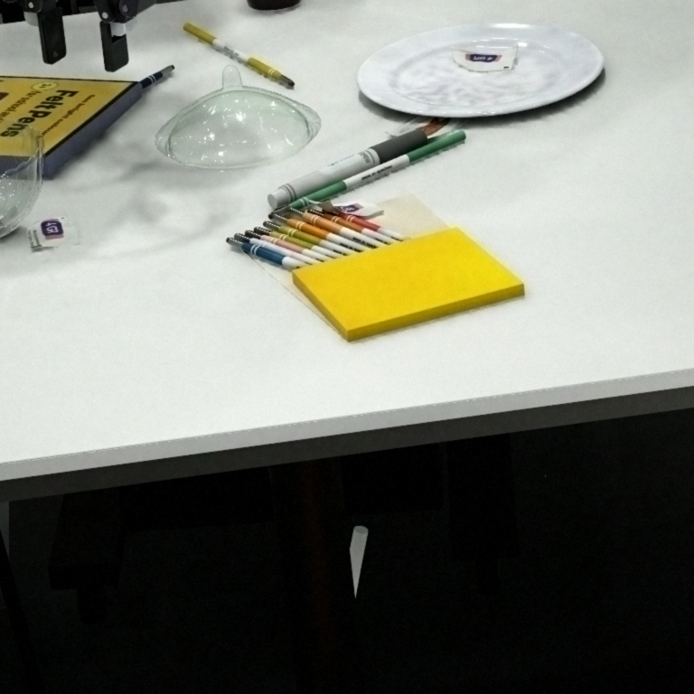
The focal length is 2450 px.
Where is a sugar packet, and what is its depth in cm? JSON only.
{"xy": [40, 236], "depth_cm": 169.3}
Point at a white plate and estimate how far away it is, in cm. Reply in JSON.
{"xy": [395, 79], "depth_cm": 188.5}
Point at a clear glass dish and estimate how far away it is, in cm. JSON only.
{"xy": [236, 136], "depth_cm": 176.7}
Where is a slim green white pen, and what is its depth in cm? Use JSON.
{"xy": [339, 189], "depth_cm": 171.4}
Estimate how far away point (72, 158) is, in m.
1.82
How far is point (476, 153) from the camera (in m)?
1.76
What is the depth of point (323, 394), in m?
1.46
